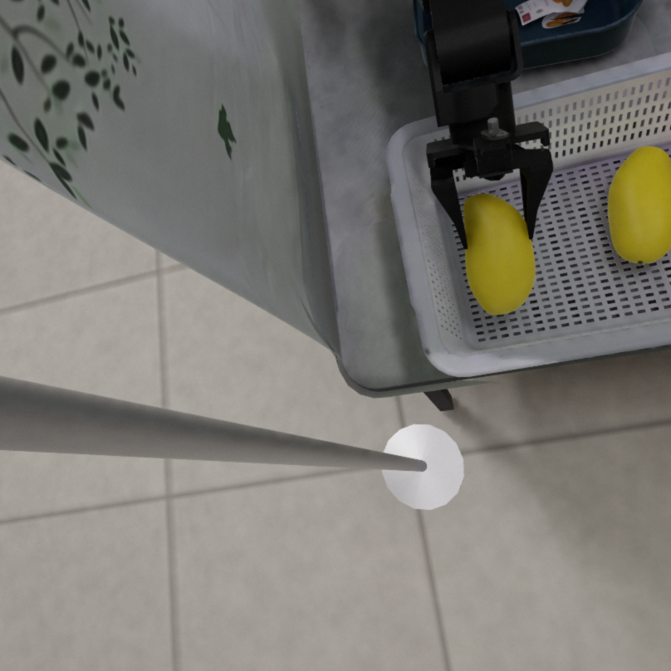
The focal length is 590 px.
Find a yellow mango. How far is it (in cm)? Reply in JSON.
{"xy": [492, 248], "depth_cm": 54.2}
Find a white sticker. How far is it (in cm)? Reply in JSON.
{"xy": [532, 12], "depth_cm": 71.2}
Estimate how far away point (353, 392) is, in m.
1.396
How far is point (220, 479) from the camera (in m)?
1.426
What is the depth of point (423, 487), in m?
1.268
